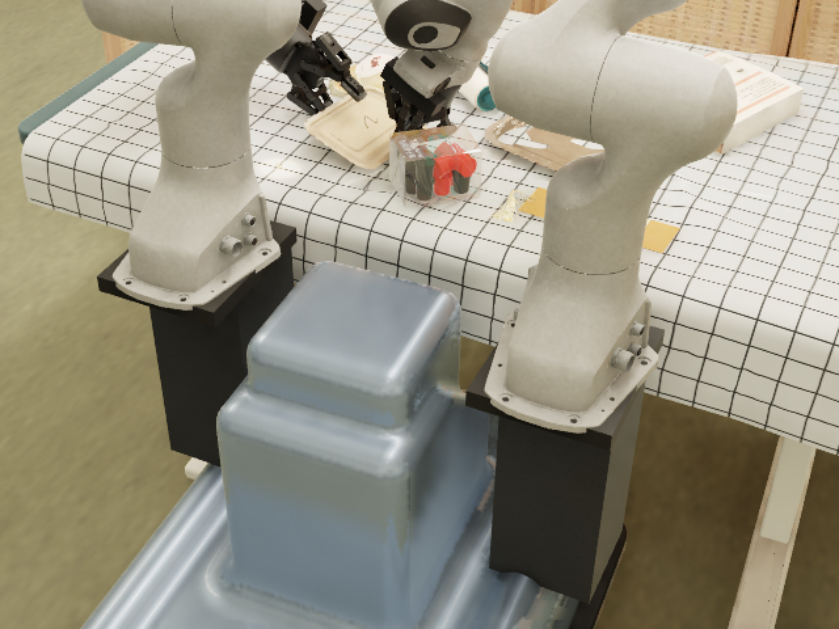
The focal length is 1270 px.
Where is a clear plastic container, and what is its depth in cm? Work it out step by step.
Pixel: (431, 156)
Endpoints: (389, 172), (482, 160)
Span in the image = sqrt((482 - 389)^2 + (172 - 160)^2) = 94 px
Actual span: about 13.6 cm
Distance from the camera = focal length * actual span / span in the image = 1270 * 13.6 / 94 = 183.7 cm
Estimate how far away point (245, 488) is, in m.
1.53
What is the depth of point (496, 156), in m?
1.86
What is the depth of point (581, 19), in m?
1.25
